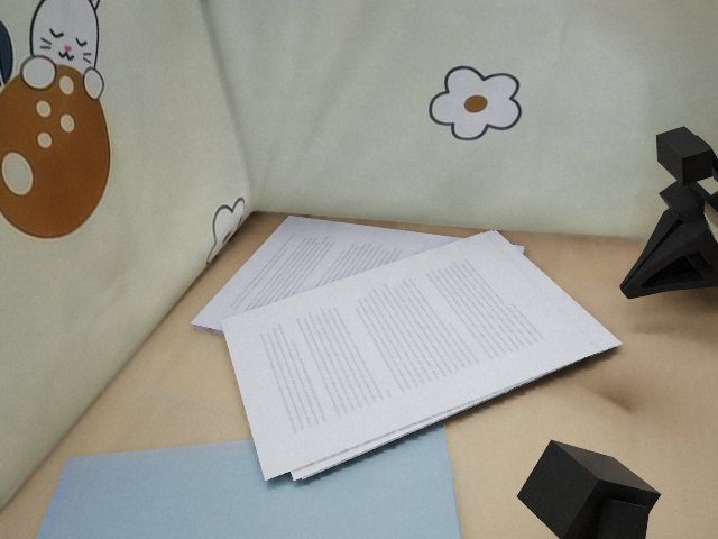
Query: In the actual world, pixel [16, 350] is how far from the white printed document located at [487, 327], in centimeters? Round it.
Result: 40 centimeters
Query: What's the camera depth reading for the white printed document located at [487, 327], in centimeters? Round it.
Result: 61 centimeters
Query: Depth comparison between pixel [76, 252] and pixel [606, 266]: which is farther?
Result: pixel [606, 266]
Query: Check whether pixel [416, 392] lies at a greater depth than pixel [272, 29]. Answer yes or no.
Result: no
